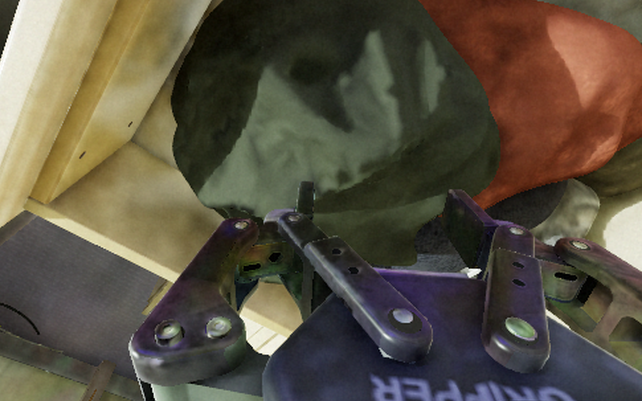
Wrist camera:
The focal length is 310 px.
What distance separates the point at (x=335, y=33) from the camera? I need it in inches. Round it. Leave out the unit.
7
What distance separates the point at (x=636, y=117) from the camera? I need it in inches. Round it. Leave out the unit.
10
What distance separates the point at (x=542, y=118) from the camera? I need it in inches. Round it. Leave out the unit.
9
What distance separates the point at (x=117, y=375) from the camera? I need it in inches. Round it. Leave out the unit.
58
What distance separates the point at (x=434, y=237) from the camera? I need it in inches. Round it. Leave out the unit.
12
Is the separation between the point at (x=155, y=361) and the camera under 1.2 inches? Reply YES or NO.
NO
